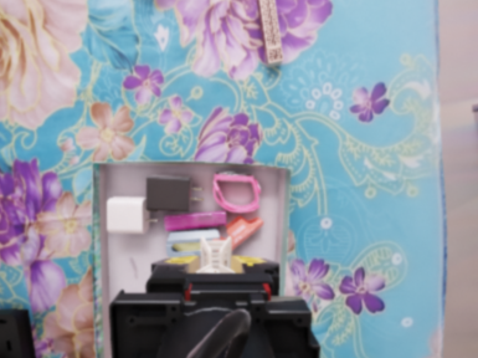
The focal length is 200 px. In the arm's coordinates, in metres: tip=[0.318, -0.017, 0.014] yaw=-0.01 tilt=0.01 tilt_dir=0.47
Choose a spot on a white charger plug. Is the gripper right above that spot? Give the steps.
White charger plug: at (121, 216)
Where the gripper would land: (215, 258)
Error right in the image ≈ -0.112 m
Error up in the image ≈ 0.034 m
Image right, in the arm's axes = (cos(yaw), sin(yaw)) = (cos(-0.01), sin(-0.01)) = (1.000, -0.010)
Image up, in the arm's axes = (-sin(yaw), cos(yaw)) = (0.010, 1.000)
Move = error right × image right + error up × image up = -0.112 × (1.000, -0.010) + 0.034 × (0.010, 1.000) = (-0.112, 0.035) m
Goal = tip + move = (0.318, -0.017) + (-0.112, 0.035) = (0.206, 0.018) m
Distance to move = √((-0.112)² + 0.035²) = 0.117 m
Lined up (within 0.02 m)? 0.117 ≥ 0.02, so no
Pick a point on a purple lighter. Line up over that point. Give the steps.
Purple lighter: at (207, 220)
Where the gripper would land: (215, 258)
Error right in the image ≈ -0.009 m
Error up in the image ≈ 0.023 m
Image right, in the arm's axes = (cos(yaw), sin(yaw)) = (cos(-0.01), sin(-0.01)) = (1.000, -0.010)
Image up, in the arm's axes = (-sin(yaw), cos(yaw)) = (0.010, 1.000)
Move = error right × image right + error up × image up = -0.009 × (1.000, -0.010) + 0.023 × (0.010, 1.000) = (-0.009, 0.023) m
Goal = tip + move = (0.318, -0.017) + (-0.009, 0.023) = (0.309, 0.006) m
Distance to move = √((-0.009)² + 0.023²) = 0.025 m
Lined up already (within 0.02 m)? 0.025 ≥ 0.02, so no
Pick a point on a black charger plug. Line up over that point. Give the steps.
Black charger plug: at (180, 198)
Where the gripper would land: (215, 258)
Error right in the image ≈ -0.041 m
Error up in the image ≈ 0.056 m
Image right, in the arm's axes = (cos(yaw), sin(yaw)) = (cos(-0.01), sin(-0.01)) = (1.000, -0.010)
Image up, in the arm's axes = (-sin(yaw), cos(yaw)) = (0.010, 1.000)
Move = error right × image right + error up × image up = -0.041 × (1.000, -0.010) + 0.056 × (0.010, 1.000) = (-0.040, 0.056) m
Goal = tip + move = (0.318, -0.017) + (-0.040, 0.056) = (0.278, 0.039) m
Distance to move = √((-0.040)² + 0.056²) = 0.069 m
Lined up already (within 0.02 m)? 0.069 ≥ 0.02, so no
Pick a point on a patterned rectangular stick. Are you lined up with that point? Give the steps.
Patterned rectangular stick: at (268, 45)
Where the gripper would land: (215, 258)
Error right in the image ≈ 0.065 m
Error up in the image ≈ 0.237 m
Image right, in the arm's axes = (cos(yaw), sin(yaw)) = (cos(-0.01), sin(-0.01)) = (1.000, -0.010)
Image up, in the arm's axes = (-sin(yaw), cos(yaw)) = (0.010, 1.000)
Move = error right × image right + error up × image up = 0.065 × (1.000, -0.010) + 0.237 × (0.010, 1.000) = (0.067, 0.236) m
Goal = tip + move = (0.318, -0.017) + (0.067, 0.236) = (0.385, 0.219) m
Distance to move = √(0.067² + 0.236²) = 0.245 m
Lined up (within 0.02 m)? 0.245 ≥ 0.02, so no
